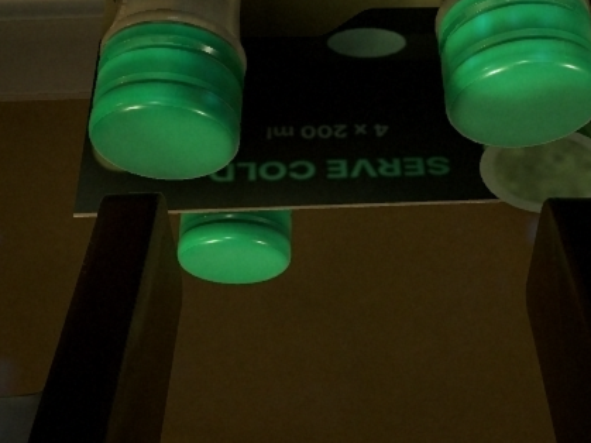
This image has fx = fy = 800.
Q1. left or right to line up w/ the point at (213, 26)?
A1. left

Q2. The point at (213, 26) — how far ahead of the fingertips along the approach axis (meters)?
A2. 0.043

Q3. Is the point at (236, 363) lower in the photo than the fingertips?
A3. yes

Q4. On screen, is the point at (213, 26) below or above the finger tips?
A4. above

